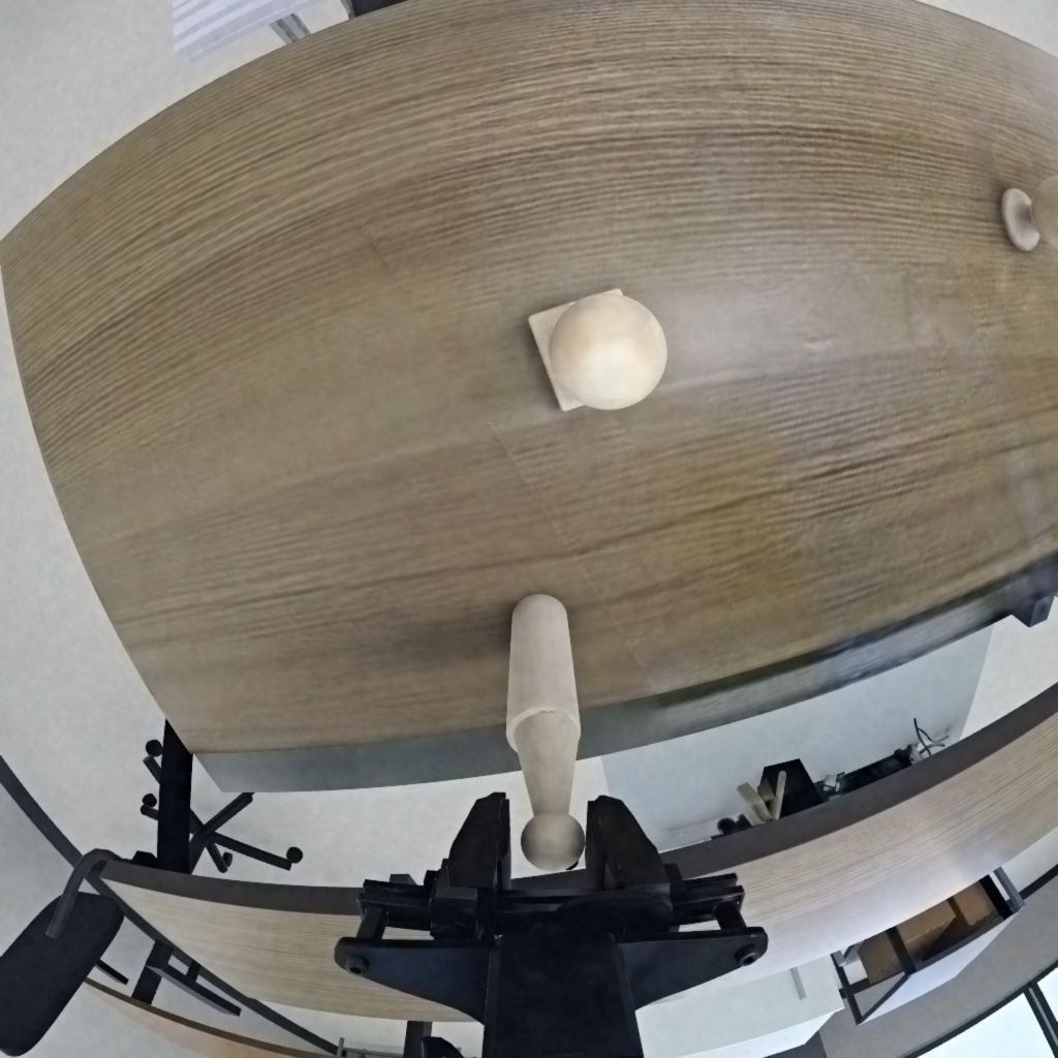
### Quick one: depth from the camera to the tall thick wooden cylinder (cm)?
20.4 cm

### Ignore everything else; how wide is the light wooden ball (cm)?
3.9 cm

